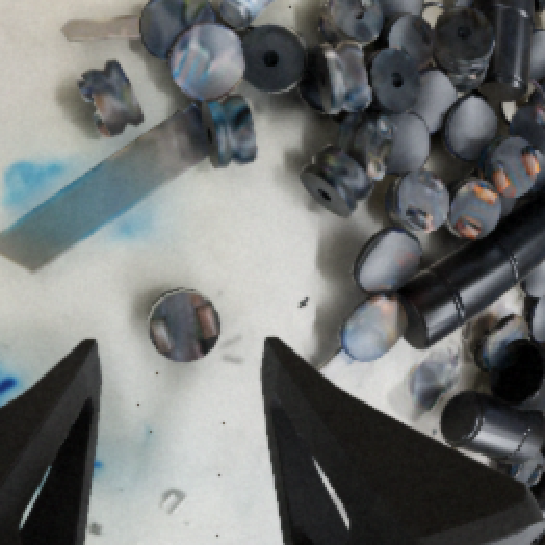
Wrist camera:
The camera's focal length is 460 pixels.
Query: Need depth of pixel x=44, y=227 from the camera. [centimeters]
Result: 12.2 centimeters
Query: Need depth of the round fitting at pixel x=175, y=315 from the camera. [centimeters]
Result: 12.6 centimeters
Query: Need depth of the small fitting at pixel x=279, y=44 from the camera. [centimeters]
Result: 11.9 centimeters
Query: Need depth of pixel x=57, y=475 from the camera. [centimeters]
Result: 8.8 centimeters
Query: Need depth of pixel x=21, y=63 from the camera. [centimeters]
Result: 11.5 centimeters
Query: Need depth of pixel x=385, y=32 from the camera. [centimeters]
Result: 13.5 centimeters
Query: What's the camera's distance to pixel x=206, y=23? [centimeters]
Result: 11.7 centimeters
